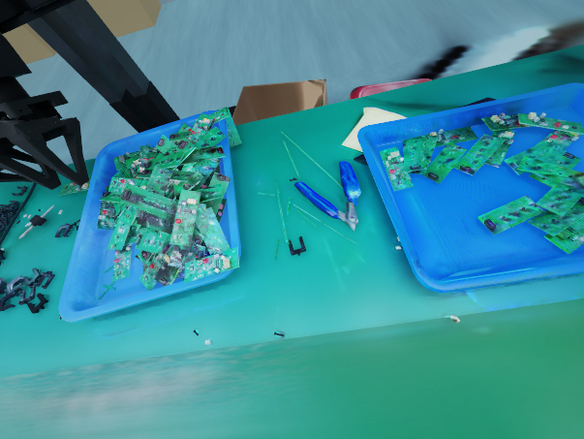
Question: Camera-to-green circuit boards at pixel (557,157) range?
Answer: 11.6in.

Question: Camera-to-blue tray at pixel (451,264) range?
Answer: 10.6in.

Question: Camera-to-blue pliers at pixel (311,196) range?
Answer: 13.6in.

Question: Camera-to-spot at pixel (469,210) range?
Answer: 11.5in.

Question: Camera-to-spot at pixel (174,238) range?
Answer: 12.1in.

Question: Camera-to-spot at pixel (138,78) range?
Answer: 30.7in.

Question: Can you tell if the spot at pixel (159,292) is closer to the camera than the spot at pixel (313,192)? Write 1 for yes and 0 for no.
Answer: 1

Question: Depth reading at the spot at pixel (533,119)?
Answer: 12.4in.

